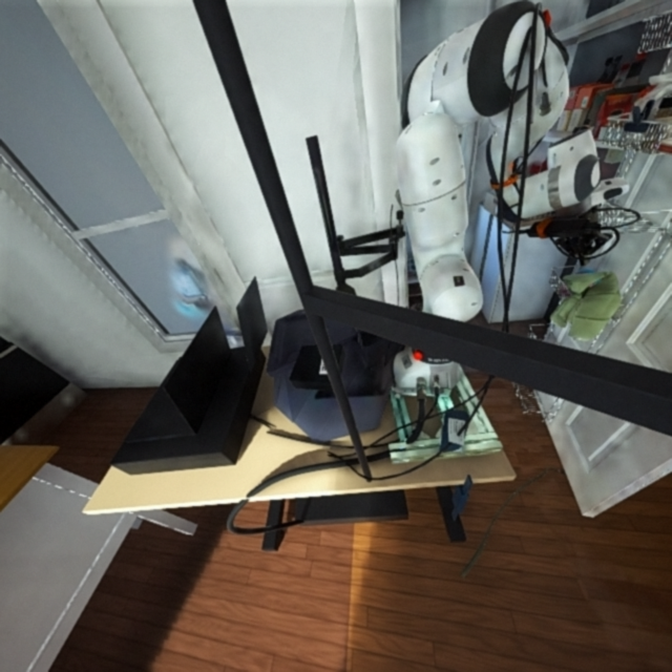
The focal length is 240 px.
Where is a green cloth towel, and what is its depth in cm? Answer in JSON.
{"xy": [585, 309], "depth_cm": 83.8}
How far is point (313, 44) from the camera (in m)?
0.757
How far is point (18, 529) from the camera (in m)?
0.737
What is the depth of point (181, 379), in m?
0.637
